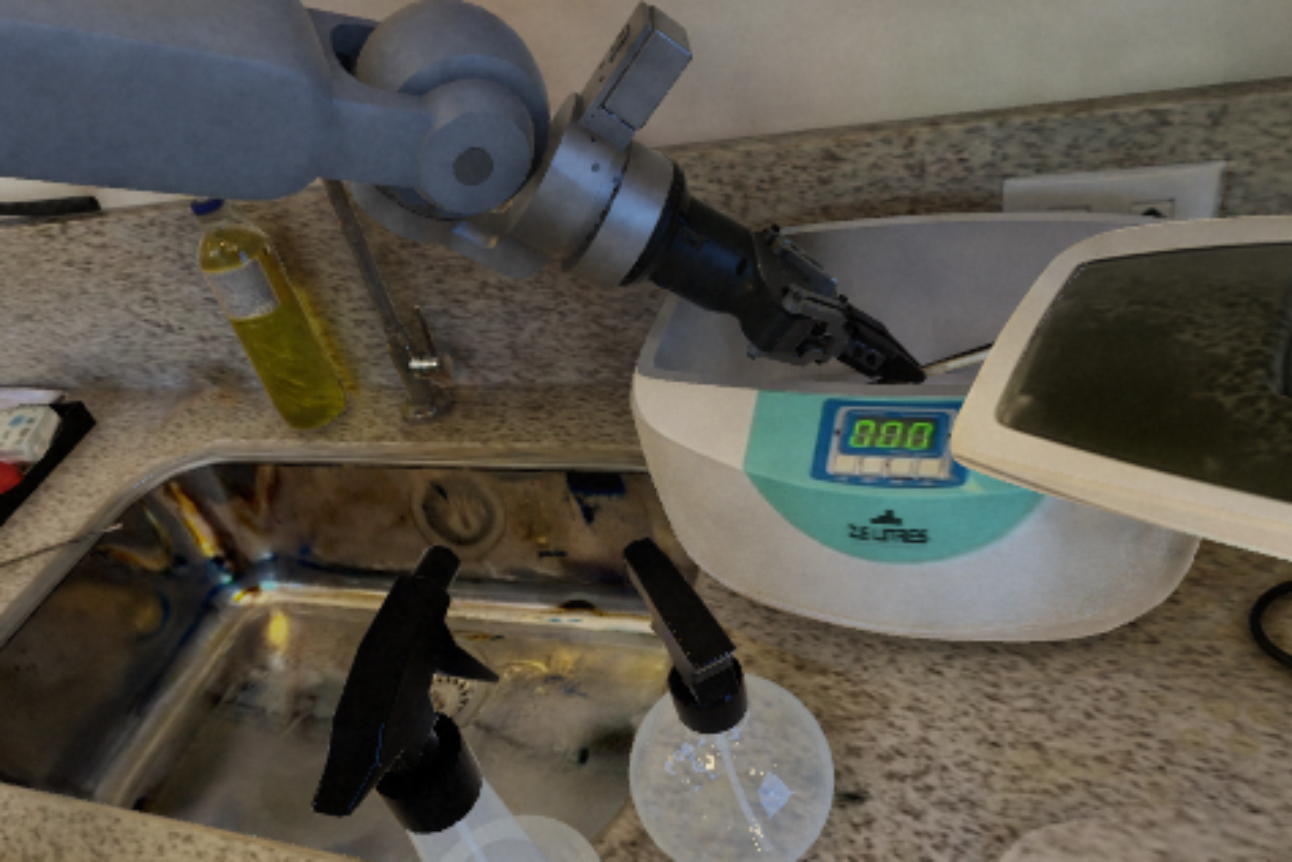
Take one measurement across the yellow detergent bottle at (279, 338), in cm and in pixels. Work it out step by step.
Actual size ≈ 18.9 cm
Endpoints: (219, 226), (326, 425)
Apparent size = √((326 − 219)² + (425 − 226)²) = 226 px
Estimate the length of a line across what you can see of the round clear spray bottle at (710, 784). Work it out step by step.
Actual size ≈ 9.3 cm
Endpoints: (634, 801), (830, 759)
Apparent size = √((830 − 634)² + (801 − 759)²) = 200 px
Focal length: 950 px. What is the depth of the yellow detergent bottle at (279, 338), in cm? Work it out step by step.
Depth = focal length × actual size / apparent size = 950 × 18.9 / 226 = 79.4 cm
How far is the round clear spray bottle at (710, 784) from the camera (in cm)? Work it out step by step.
Depth = focal length × actual size / apparent size = 950 × 9.3 / 200 = 44.2 cm
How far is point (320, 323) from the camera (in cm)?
86.0
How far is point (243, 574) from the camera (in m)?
0.982
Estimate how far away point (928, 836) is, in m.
0.458
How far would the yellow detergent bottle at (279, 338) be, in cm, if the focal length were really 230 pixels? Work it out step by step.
Depth = focal length × actual size / apparent size = 230 × 18.9 / 226 = 19.2 cm
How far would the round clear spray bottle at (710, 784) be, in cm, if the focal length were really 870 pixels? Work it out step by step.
Depth = focal length × actual size / apparent size = 870 × 9.3 / 200 = 40.5 cm
